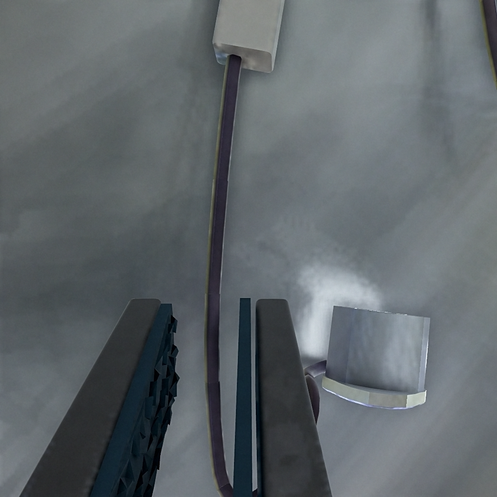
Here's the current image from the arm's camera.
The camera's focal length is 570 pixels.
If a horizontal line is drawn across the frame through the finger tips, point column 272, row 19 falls above it.
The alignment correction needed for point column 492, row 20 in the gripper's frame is 0.06 m to the right and 0.06 m up.
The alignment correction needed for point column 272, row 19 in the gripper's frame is 0.01 m to the right and 0.06 m up.
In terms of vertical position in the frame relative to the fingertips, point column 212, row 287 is further up.
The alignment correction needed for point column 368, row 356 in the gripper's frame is 0.03 m to the right and 0.01 m down.
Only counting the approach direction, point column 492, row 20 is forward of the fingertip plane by 0.04 m.
